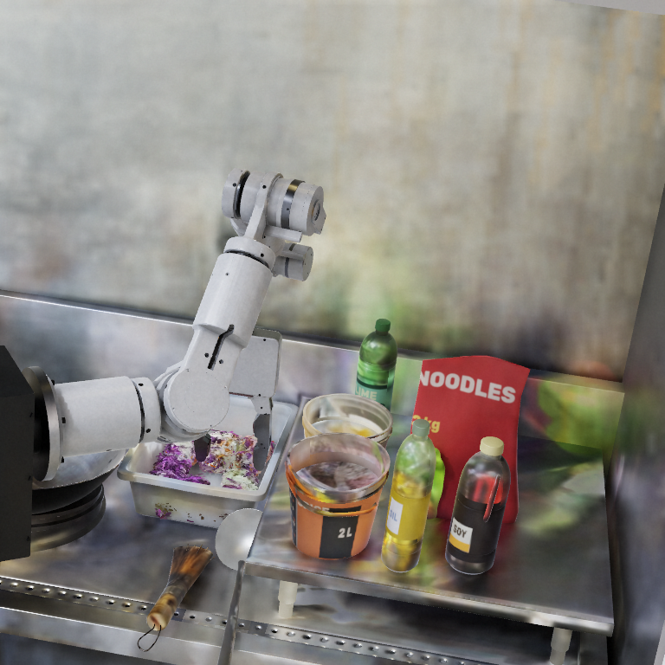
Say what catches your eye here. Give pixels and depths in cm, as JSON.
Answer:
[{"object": "dark sauce bottle", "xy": [484, 469], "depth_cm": 249.7}, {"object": "orange tub", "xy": [321, 485], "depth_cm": 260.0}, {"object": "brown bamboo wok brush", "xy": [194, 561], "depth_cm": 267.9}, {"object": "green plastic bottle", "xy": [379, 364], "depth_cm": 291.2}, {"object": "long silver ladle", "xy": [237, 532], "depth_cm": 278.5}]

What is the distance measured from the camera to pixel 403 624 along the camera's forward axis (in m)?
2.63

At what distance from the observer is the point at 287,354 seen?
3080 mm

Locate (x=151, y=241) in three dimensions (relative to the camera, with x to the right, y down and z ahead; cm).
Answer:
(-37.7, -19.1, 307.0)

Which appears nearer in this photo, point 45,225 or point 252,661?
point 252,661

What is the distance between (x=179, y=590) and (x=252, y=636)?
15.9 centimetres

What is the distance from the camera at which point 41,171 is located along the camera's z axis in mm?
3037

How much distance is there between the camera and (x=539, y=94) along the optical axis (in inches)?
112.06

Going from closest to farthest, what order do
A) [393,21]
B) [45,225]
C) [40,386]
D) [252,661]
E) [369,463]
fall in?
[40,386]
[252,661]
[369,463]
[393,21]
[45,225]

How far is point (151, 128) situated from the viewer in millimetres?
2970

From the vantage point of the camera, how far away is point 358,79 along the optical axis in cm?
287.7

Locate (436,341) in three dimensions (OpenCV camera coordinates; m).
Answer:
(0.219, 0.019, 3.083)

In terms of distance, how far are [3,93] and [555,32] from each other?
1110 mm

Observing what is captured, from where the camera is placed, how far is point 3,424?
2.12m

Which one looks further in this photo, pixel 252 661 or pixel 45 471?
pixel 252 661

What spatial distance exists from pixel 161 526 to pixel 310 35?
0.99m

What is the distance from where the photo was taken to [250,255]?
2.38m

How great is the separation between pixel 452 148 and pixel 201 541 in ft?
3.00
